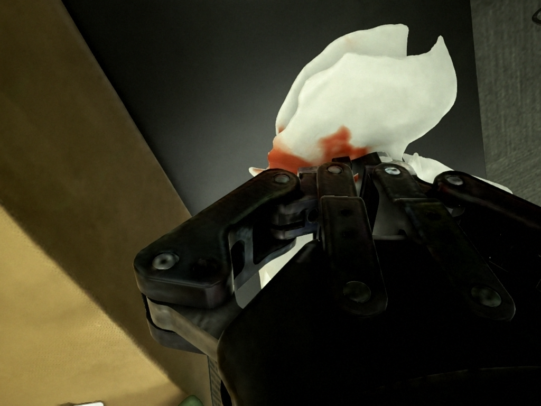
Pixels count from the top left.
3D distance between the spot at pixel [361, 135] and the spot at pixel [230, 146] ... 0.326 metres
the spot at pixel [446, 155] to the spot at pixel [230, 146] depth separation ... 0.081 metres
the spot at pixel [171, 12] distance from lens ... 0.358 metres
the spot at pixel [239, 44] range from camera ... 0.387 metres
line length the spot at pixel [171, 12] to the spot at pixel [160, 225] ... 0.199 metres
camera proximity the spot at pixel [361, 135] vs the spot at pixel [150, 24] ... the spot at pixel [361, 135]
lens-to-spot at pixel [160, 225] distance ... 0.332 metres
